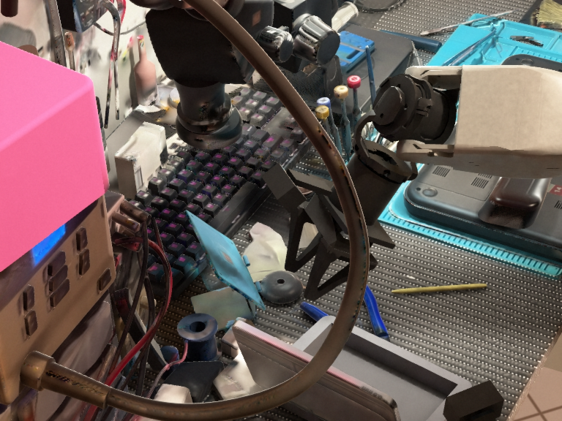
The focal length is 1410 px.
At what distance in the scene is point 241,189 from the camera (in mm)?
1663

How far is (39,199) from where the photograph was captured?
1.11 metres

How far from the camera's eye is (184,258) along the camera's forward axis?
62.04 inches

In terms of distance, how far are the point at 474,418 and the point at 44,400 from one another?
389 mm

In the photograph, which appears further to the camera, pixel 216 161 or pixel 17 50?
pixel 216 161

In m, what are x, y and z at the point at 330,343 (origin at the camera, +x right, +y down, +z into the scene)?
(0.042, 0.113, 1.196)

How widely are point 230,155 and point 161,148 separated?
8.4cm

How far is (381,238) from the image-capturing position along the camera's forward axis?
1416 mm

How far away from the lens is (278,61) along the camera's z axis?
4.826 feet

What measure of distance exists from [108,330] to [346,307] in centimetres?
27.2

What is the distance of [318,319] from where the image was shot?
1510 millimetres

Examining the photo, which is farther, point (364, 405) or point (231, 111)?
point (231, 111)

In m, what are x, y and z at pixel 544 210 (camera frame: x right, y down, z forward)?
(0.299, 0.000, 1.599)

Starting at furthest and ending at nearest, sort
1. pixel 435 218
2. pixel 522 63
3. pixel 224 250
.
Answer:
pixel 522 63 → pixel 435 218 → pixel 224 250

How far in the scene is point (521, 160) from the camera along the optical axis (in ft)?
4.43

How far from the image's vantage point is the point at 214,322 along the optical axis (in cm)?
146.8

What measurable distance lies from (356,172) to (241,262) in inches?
7.93
